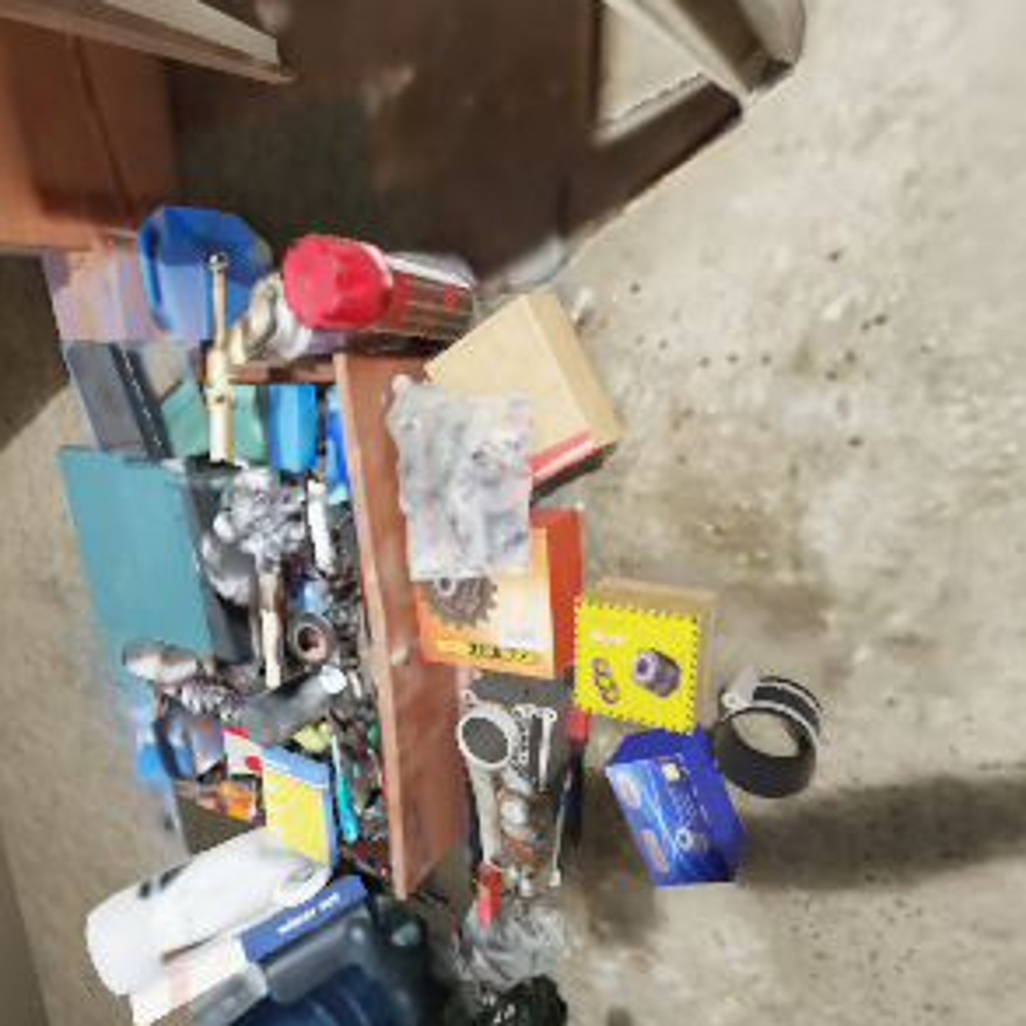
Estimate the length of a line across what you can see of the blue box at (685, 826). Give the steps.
Physical span ≈ 16.5 cm
Edge pixels: (646, 732), (708, 881)
Apparent span = sqrt((708 - 646)^2 + (881 - 732)^2) = 161 px
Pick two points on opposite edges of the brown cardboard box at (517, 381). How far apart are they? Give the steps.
Physical span ≈ 15.2 cm
Edge pixels: (485, 322), (564, 468)
Apparent span = sqrt((564 - 485)^2 + (468 - 322)^2) = 166 px
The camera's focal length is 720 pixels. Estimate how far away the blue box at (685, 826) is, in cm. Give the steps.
Depth = focal length * physical span / apparent span = 720 * 16.5 / 161 = 73.8 cm
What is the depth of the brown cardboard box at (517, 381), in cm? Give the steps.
Depth = focal length * physical span / apparent span = 720 * 15.2 / 166 = 65.9 cm
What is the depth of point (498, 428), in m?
0.658
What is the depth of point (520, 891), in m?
0.948
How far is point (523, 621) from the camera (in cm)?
73.5
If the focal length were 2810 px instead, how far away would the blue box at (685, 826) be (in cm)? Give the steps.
Depth = focal length * physical span / apparent span = 2810 * 16.5 / 161 = 288.0 cm
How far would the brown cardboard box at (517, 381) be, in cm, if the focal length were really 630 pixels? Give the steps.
Depth = focal length * physical span / apparent span = 630 * 15.2 / 166 = 57.7 cm
